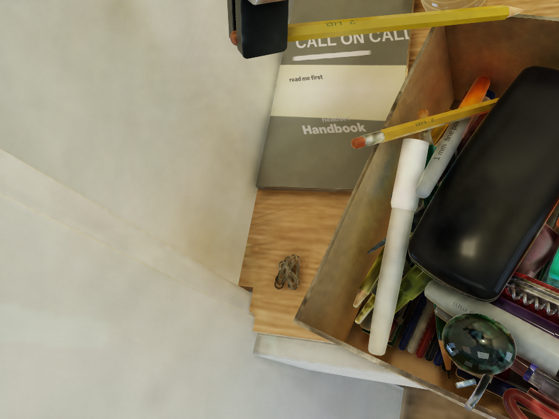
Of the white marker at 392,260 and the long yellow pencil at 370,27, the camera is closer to the long yellow pencil.
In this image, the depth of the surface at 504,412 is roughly 33.6 cm.
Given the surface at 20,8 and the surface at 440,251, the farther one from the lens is the surface at 440,251.
